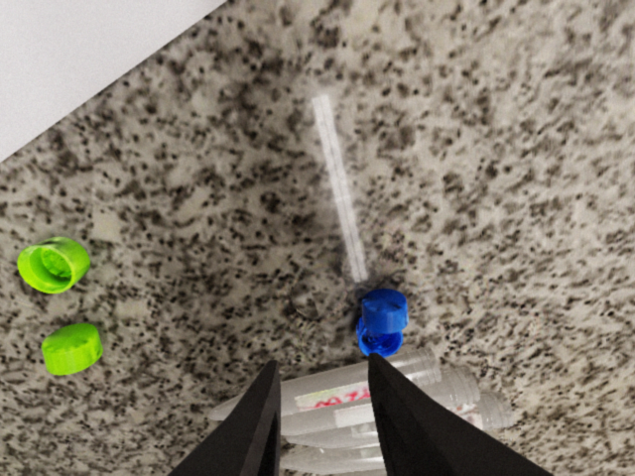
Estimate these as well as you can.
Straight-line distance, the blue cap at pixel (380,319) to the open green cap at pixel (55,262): 5.7 in.
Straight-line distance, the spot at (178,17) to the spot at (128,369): 6.3 in.
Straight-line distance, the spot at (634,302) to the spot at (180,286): 8.8 in.
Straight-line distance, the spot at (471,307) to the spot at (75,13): 7.9 in.
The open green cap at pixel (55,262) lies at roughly 5.3 in from the camera.
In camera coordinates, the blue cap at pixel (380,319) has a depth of 5.2 in.
